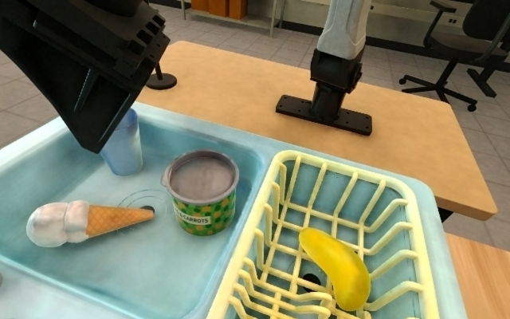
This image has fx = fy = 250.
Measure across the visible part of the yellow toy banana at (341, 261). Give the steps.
True size ≈ 3.0 cm
Edges: (325, 272), (356, 253)
Size in pixels = √((356 − 325)² + (272 − 253)²) = 36 px
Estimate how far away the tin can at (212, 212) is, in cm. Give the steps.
True size ≈ 5.6 cm
Edges: (176, 216), (235, 210)
Size in pixels = √((235 − 176)² + (216 − 210)²) = 59 px
Depth = focal length × true size / size in pixels = 250 × 5.6 / 59 = 23.7 cm
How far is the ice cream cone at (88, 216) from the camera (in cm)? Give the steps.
True size ≈ 3.2 cm
Edges: (86, 201), (92, 236)
Size in pixels = √((92 − 86)² + (236 − 201)²) = 36 px
Depth = focal length × true size / size in pixels = 250 × 3.2 / 36 = 22.2 cm
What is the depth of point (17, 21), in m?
0.11
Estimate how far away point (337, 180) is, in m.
0.25
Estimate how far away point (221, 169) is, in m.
0.24
